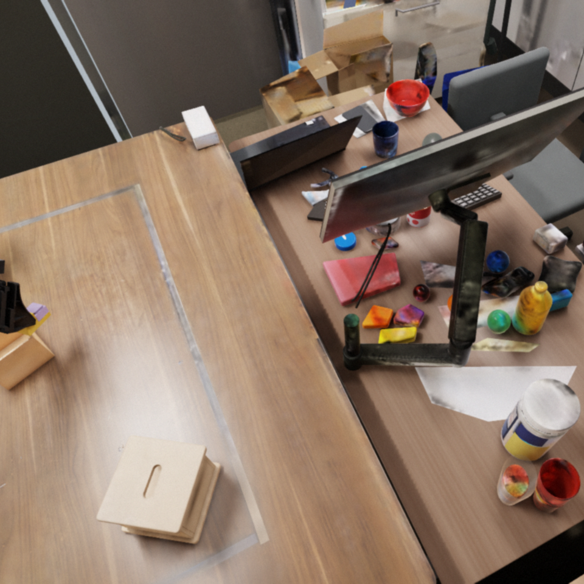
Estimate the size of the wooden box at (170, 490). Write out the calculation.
Real span: about 18.4 cm
Opposite edges: (113, 473), (210, 502)
Span in the image = sqrt((210 - 113)^2 + (502 - 473)^2) = 101 px
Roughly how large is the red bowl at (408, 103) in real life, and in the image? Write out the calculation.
Real span: about 13.9 cm
Opposite edges: (387, 98), (428, 98)
Span in the image = 428 - 387 = 41 px
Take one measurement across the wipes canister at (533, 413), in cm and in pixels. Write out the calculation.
Real span: about 10.5 cm
Opposite edges: (519, 400), (559, 439)
Span in the image = sqrt((559 - 519)^2 + (439 - 400)^2) = 56 px
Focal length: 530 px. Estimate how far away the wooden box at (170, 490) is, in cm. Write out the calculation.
Distance = focal length * real span / span in the image = 530 * 18.4 / 101 = 96.6 cm
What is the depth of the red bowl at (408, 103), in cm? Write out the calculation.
Distance = focal length * real span / span in the image = 530 * 13.9 / 41 = 179.7 cm
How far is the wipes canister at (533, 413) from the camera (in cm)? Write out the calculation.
Distance = focal length * real span / span in the image = 530 * 10.5 / 56 = 99.4 cm
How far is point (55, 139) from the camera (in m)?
2.70
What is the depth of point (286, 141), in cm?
175.5
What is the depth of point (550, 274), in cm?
139.1
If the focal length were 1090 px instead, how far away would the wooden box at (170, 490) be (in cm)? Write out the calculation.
Distance = focal length * real span / span in the image = 1090 * 18.4 / 101 = 198.6 cm
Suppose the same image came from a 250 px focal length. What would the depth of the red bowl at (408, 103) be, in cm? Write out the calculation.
Distance = focal length * real span / span in the image = 250 * 13.9 / 41 = 84.8 cm
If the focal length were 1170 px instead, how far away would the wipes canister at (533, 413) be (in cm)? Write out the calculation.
Distance = focal length * real span / span in the image = 1170 * 10.5 / 56 = 219.4 cm
